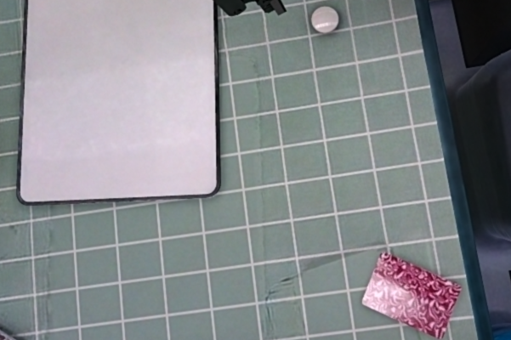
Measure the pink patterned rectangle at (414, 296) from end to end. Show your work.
Physical span ≈ 8.5 cm
Opposite edges: (371, 277), (451, 313)
Span in the image = √((451 − 371)² + (313 − 277)²) = 88 px
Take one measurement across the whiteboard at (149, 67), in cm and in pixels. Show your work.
Physical span ≈ 22.5 cm
Opposite edges: (21, 70), (219, 66)
Span in the image = √((219 − 21)² + (70 − 66)²) = 198 px
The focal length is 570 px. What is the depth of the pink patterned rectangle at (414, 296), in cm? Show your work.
Distance from the camera = focal length × physical span ÷ span in the image = 570 × 8.5 ÷ 88 = 55.1 cm
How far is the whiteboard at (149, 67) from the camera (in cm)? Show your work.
Distance from the camera = focal length × physical span ÷ span in the image = 570 × 22.5 ÷ 198 = 64.8 cm
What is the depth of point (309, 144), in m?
0.61
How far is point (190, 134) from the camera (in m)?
0.61
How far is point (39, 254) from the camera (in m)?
0.61
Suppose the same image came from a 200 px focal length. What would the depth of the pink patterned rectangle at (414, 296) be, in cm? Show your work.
Distance from the camera = focal length × physical span ÷ span in the image = 200 × 8.5 ÷ 88 = 19.3 cm
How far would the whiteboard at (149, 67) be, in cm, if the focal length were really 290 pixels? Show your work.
Distance from the camera = focal length × physical span ÷ span in the image = 290 × 22.5 ÷ 198 = 33.0 cm
